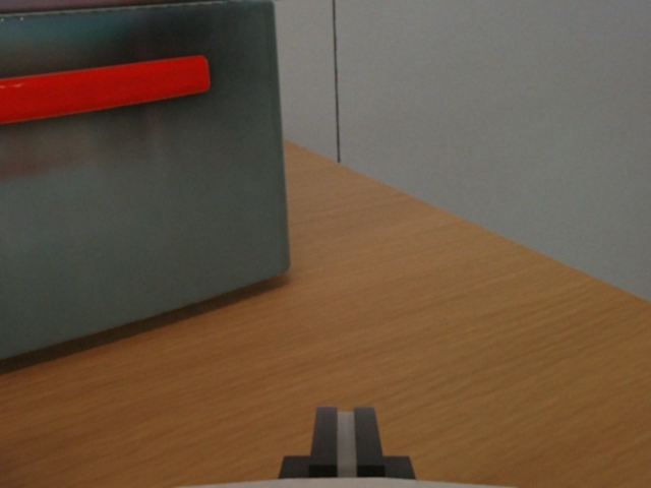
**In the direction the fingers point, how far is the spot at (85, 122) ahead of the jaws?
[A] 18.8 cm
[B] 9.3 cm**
A

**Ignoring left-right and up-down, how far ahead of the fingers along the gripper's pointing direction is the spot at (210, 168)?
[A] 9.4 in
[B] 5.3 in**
A

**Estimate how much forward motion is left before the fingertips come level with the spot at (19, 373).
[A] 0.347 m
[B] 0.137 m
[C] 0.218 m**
C

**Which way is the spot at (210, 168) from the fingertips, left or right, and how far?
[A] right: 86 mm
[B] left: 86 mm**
B

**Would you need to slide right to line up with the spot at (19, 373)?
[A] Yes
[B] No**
B

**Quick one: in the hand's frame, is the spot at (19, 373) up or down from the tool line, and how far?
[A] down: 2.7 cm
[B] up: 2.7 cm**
A

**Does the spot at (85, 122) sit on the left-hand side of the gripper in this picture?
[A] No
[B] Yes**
B

